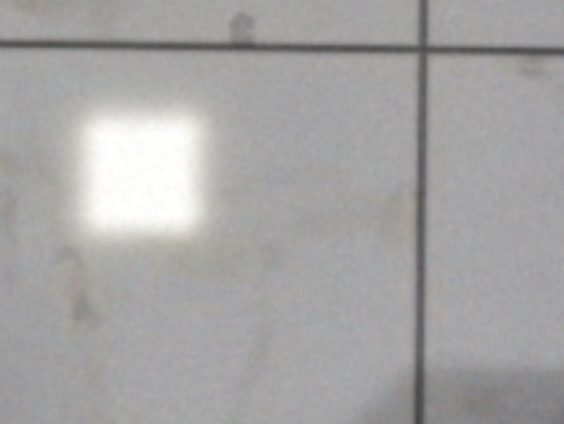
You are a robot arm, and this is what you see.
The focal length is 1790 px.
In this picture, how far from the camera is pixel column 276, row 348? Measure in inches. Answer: Estimated at 42.7 inches.
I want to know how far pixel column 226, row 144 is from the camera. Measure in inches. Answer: The camera is 42.1 inches from pixel column 226, row 144.
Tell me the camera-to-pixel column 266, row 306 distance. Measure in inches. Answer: Looks like 42.6 inches.
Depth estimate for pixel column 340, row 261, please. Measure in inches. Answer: Estimated at 42.2 inches.
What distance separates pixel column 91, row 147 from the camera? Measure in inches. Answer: Pixel column 91, row 147 sits about 42.6 inches away.
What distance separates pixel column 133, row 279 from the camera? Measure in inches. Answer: Maybe 42.9 inches.
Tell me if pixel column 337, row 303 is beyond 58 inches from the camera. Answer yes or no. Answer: No
